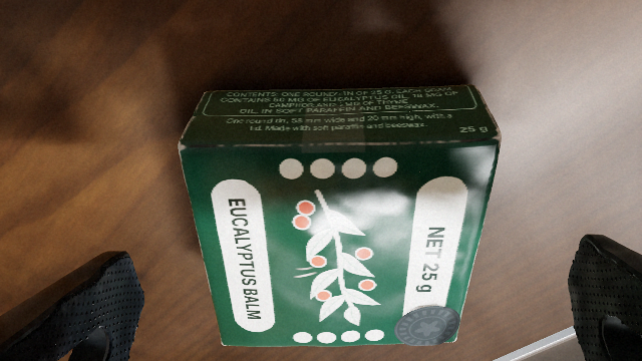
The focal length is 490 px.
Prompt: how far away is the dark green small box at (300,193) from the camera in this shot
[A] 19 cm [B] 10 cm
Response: [B]

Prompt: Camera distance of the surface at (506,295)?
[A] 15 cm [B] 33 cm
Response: [A]

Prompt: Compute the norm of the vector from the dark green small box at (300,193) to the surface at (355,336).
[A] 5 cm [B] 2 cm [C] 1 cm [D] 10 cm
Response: [A]

